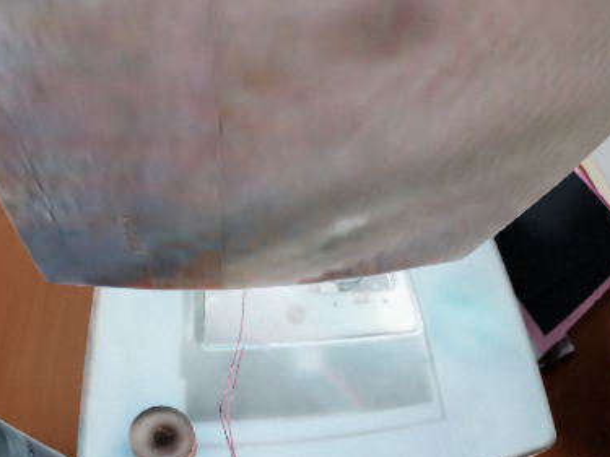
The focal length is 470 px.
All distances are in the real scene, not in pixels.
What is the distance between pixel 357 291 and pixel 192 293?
0.061 m

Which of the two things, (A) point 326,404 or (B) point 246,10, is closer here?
(B) point 246,10

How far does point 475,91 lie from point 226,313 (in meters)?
0.125

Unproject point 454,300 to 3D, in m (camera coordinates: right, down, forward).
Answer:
(0.059, 0.028, 0.180)

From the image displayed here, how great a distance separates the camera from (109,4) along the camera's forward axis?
0.139 ft

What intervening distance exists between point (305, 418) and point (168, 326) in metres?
0.057

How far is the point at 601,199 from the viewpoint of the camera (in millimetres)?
353

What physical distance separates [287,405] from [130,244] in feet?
0.304

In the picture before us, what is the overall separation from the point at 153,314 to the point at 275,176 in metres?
0.113

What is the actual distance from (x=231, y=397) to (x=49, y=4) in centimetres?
13.0

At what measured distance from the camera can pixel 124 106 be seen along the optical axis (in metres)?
0.054

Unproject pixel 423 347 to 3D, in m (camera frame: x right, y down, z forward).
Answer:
(0.044, 0.043, 0.166)

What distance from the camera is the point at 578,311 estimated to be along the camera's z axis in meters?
0.278

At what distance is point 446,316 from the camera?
0.175 meters

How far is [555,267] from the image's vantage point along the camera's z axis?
0.298m

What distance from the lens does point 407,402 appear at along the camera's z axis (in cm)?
15.2

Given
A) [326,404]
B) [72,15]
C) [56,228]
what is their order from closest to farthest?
1. [72,15]
2. [56,228]
3. [326,404]

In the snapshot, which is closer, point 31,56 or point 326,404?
point 31,56

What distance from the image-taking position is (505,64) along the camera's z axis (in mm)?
56

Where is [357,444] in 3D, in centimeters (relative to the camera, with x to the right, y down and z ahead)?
(1.8, 6.9, 14.1)

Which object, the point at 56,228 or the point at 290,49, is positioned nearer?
the point at 290,49

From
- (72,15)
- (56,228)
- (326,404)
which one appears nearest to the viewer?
(72,15)

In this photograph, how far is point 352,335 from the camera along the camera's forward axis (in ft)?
0.537
